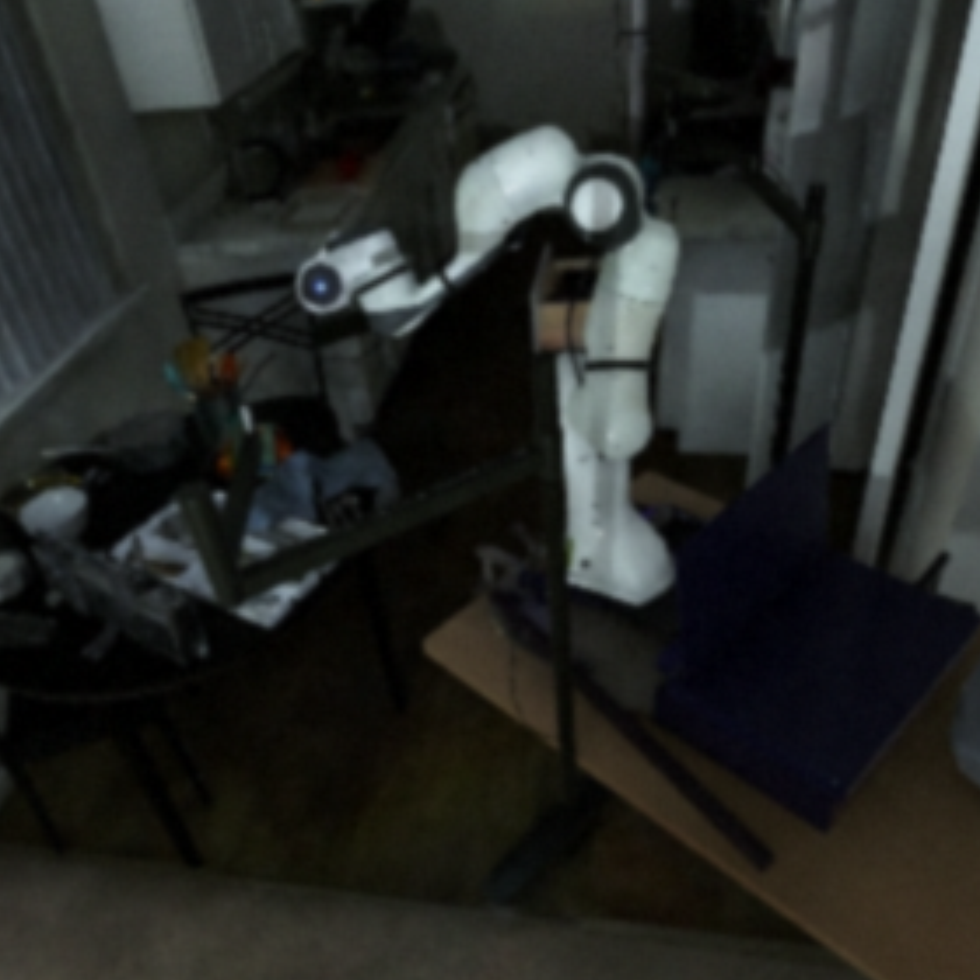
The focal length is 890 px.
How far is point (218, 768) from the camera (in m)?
2.52
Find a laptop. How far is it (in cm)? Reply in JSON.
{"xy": [785, 677], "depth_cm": 132.4}
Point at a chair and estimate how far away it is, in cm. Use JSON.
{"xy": [40, 729], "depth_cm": 210.0}
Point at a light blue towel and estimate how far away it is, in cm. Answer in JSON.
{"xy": [288, 484], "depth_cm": 216.5}
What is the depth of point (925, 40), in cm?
235.6
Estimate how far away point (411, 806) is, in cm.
234.8
